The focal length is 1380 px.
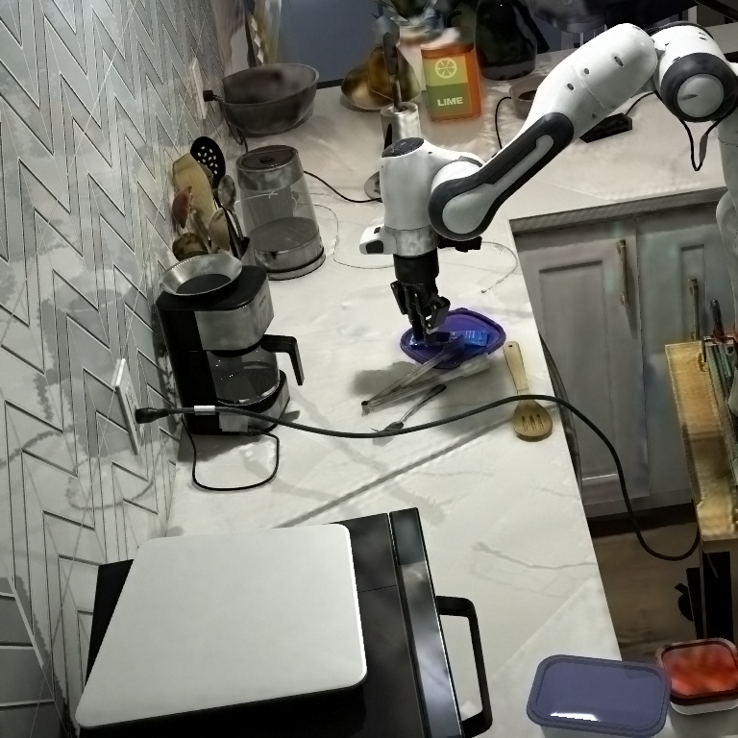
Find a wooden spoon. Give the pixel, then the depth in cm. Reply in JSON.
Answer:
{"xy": [522, 408], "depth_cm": 225.4}

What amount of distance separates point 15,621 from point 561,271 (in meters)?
1.81

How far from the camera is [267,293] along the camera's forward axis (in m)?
2.27

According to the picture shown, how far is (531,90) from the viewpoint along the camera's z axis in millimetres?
3331

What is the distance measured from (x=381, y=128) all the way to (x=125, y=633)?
2.18 metres

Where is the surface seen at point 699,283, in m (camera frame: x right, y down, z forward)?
(0.717, -0.185, 2.989)

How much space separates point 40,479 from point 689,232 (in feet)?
5.85

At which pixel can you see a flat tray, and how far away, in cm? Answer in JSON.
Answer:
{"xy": [296, 644], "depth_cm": 134.7}

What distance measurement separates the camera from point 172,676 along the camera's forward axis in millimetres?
1336

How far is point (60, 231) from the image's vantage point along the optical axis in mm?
1762

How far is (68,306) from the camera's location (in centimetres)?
175.3

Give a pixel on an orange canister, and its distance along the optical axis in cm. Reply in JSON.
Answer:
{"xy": [443, 77], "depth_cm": 330.0}

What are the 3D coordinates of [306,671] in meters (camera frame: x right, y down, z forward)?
(-0.060, 0.289, 1.314)

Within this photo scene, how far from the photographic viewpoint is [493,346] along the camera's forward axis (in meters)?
2.43

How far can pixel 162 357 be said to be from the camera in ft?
7.52

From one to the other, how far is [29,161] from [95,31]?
541 millimetres

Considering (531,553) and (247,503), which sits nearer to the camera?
(531,553)

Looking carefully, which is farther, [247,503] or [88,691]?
[247,503]

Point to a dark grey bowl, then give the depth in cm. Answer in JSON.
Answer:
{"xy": [277, 92], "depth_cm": 358.7}

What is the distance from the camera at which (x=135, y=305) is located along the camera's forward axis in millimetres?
2136

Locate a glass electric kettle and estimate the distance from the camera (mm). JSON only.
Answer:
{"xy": [297, 232], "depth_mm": 2739}

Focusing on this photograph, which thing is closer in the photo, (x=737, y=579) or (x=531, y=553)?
(x=531, y=553)
